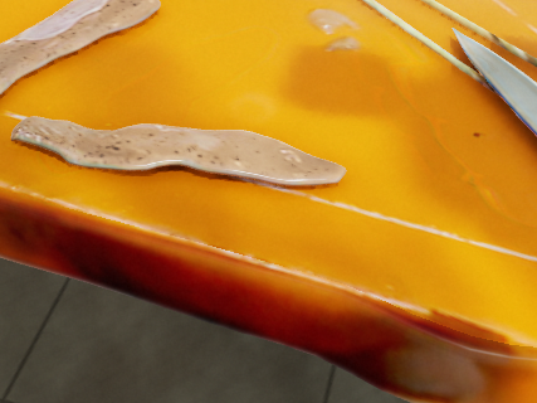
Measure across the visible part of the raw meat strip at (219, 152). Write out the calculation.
Actual size ~ 13.6 cm
Opposite edges: (11, 134), (340, 164)
Size in pixels = sqrt((340 - 11)**2 + (164 - 134)**2) = 330 px
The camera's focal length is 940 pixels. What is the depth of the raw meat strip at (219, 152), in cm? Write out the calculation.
Depth = focal length * actual size / size in pixels = 940 * 13.6 / 330 = 38.7 cm
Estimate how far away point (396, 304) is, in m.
0.334
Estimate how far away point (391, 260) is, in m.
0.350
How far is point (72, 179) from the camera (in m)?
0.379
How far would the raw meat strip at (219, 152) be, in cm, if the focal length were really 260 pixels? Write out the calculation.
Depth = focal length * actual size / size in pixels = 260 * 13.6 / 330 = 10.7 cm
